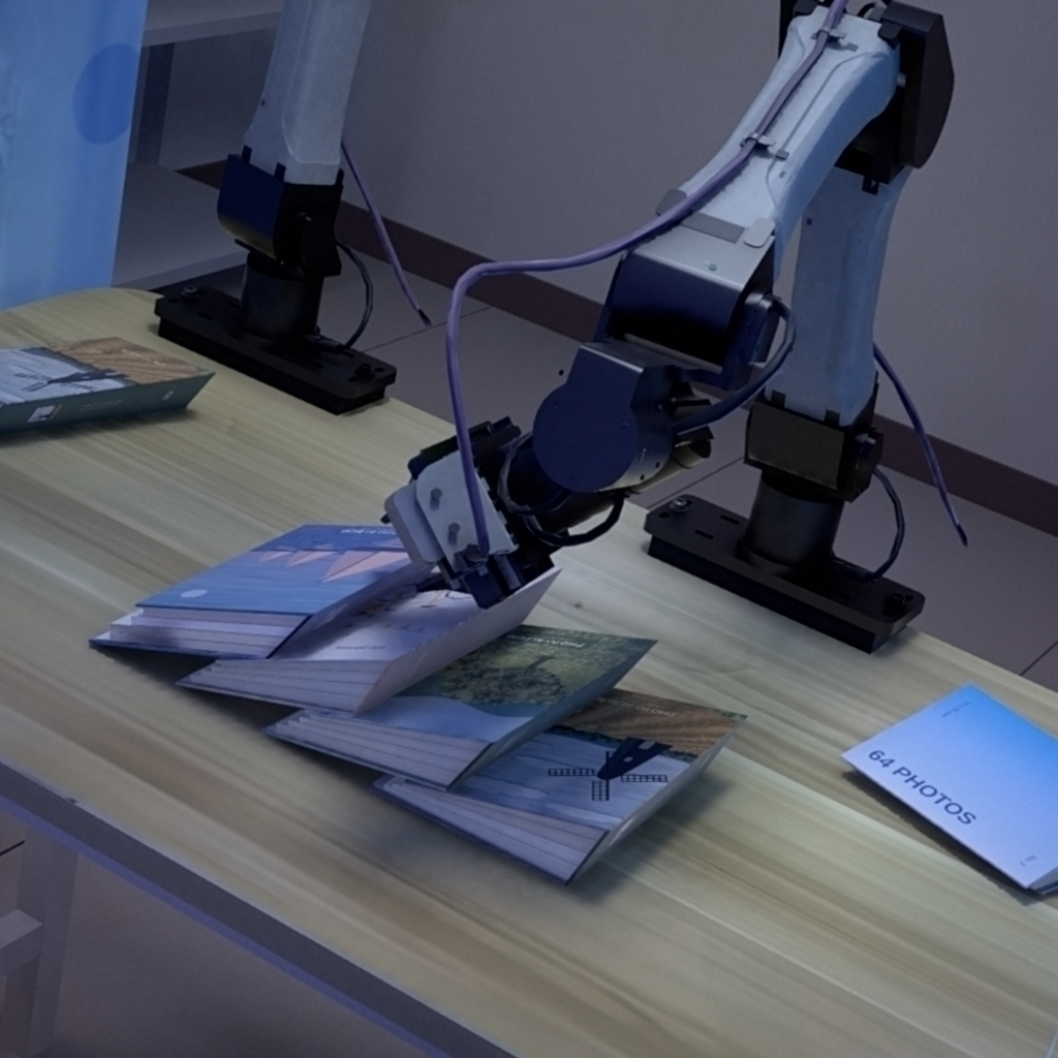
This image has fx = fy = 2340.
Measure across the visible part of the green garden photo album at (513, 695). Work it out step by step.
True size ~ 20.4 cm
Opposite edges: (347, 760), (658, 640)
Size in pixels = sqrt((658 - 347)**2 + (760 - 640)**2) = 333 px
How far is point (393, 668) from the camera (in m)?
1.295
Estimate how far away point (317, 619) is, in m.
1.334
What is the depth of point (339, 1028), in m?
2.313
